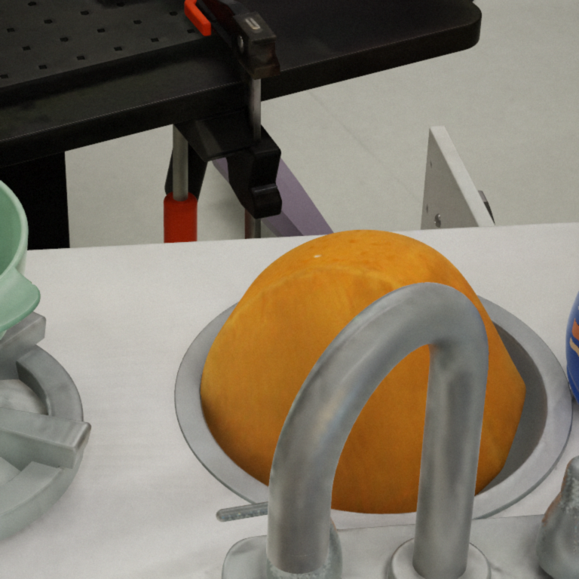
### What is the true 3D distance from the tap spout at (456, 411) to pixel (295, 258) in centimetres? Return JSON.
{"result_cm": 16.8}

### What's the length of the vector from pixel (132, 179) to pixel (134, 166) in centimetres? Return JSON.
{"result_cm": 2.8}

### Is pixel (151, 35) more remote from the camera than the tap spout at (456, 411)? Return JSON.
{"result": true}

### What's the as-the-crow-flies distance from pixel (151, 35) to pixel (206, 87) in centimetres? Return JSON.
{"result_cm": 5.7}

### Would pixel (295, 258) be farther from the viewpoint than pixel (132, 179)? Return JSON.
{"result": false}

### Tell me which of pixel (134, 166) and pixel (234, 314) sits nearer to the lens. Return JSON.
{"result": "pixel (234, 314)"}

